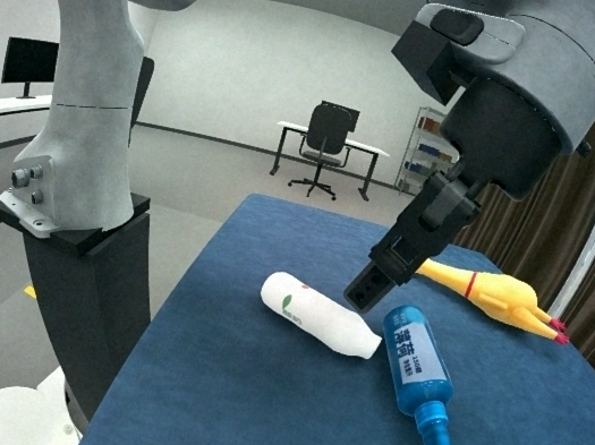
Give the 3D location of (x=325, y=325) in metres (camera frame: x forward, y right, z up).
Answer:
(0.237, 0.023, -0.087)

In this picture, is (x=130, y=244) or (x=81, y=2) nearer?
(x=81, y=2)

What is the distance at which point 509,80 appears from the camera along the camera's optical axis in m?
0.112

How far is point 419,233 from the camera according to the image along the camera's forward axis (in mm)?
131

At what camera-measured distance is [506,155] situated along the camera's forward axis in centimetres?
12.5

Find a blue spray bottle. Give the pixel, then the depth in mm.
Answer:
(418,347), 207 mm

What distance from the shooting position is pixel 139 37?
0.838 feet

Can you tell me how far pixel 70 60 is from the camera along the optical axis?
8.28 inches

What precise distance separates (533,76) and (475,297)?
338 millimetres

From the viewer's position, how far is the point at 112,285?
12.80 inches

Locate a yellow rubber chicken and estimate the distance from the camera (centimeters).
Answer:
(508, 305), 31.8 centimeters

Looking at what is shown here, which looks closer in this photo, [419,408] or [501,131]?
[501,131]

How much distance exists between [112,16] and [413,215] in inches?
12.95

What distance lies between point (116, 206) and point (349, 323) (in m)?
0.295

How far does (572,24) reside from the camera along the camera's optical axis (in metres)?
0.080

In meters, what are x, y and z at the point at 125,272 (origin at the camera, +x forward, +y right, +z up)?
(0.356, -0.239, -0.068)

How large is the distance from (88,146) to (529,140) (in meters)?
0.380

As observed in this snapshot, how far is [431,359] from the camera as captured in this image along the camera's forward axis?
0.192 m

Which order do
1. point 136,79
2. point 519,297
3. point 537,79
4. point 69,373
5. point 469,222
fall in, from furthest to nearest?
point 69,373, point 519,297, point 136,79, point 469,222, point 537,79

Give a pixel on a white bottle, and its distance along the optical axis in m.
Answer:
[333, 326], 0.234 m
